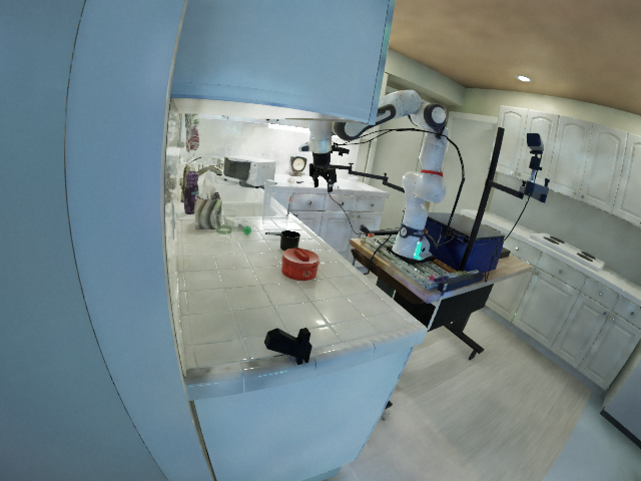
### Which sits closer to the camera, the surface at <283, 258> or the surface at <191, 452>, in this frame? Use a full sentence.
Of the surface at <283, 258> and the surface at <191, 452>, the shallower in depth is the surface at <191, 452>.

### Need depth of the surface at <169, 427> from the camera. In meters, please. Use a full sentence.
The camera depth at the surface at <169, 427> is 0.417m.

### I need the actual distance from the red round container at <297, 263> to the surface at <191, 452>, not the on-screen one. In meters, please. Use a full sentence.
The segment joining the red round container at <297, 263> and the surface at <191, 452> has a length of 0.609m.

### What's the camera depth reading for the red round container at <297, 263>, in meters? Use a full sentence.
The red round container at <297, 263> appears at a camera distance of 0.876m.

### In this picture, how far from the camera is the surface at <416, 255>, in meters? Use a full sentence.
From where the picture was taken, the surface at <416, 255> is about 1.308m away.

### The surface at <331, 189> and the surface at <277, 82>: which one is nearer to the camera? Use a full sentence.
For the surface at <331, 189> versus the surface at <277, 82>, closer to the camera is the surface at <277, 82>.

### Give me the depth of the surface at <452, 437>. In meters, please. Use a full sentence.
Relative to the camera, the surface at <452, 437> sits at a depth of 1.247m.

